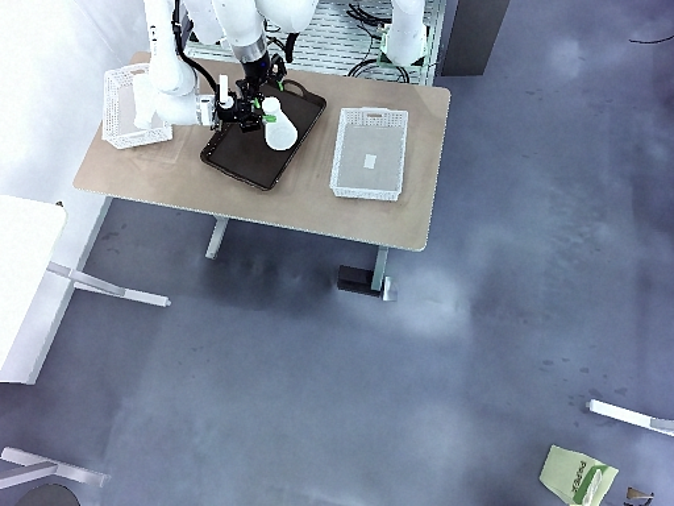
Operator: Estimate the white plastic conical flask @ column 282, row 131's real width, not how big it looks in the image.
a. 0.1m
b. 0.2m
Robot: a.
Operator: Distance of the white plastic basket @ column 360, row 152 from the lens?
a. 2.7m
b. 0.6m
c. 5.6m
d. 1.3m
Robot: d.
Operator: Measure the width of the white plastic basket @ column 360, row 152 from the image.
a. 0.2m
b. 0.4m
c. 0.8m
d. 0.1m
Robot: a.
